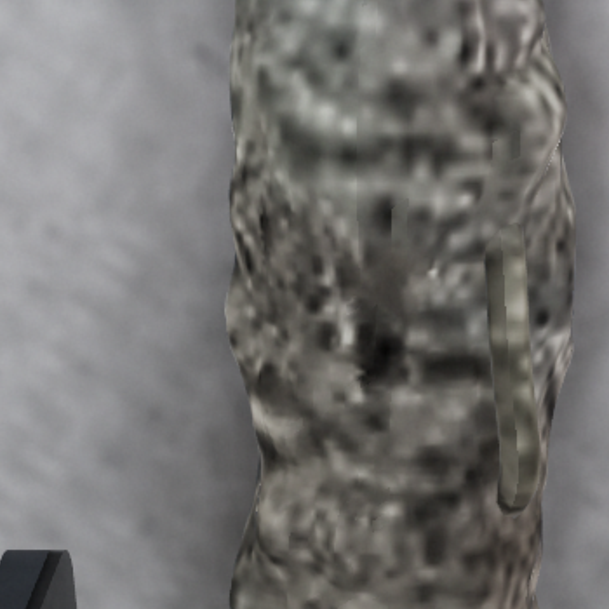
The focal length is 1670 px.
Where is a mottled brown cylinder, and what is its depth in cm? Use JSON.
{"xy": [461, 113], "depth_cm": 18.8}
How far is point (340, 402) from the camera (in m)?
0.201
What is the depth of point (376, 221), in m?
0.191
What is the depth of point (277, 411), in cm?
20.5
